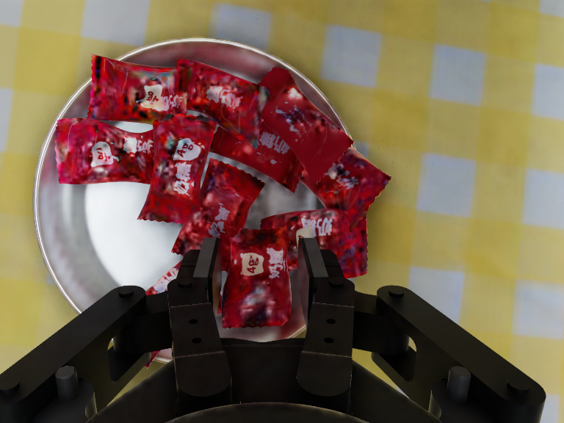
how far away is the point at [282, 373] from the camera in this shot
(in cm) Leave out the unit.
Answer:
13.0
Which would the camera see as farther away: the red wrapped candy at pixel [248, 281] or the point at [144, 396]?
Answer:
red wrapped candy at pixel [248, 281]
How much is the distance from the point at [54, 56] to the red wrapped candy at pixel [248, 281]? (in cm) Leave out the unit.
Answer:
13.1
Say the depth of the point at [398, 256]. (in cm) Leave out the unit.
Answer:
24.9
Check the photo: how much farther is the point at [482, 79] than the point at [54, 56]? (in cm) Leave out the unit.
Answer:
3.9
How far away does the point at [155, 258] sit from the point where this was shot? (in cm) Leave out the unit.
Answer:
22.6
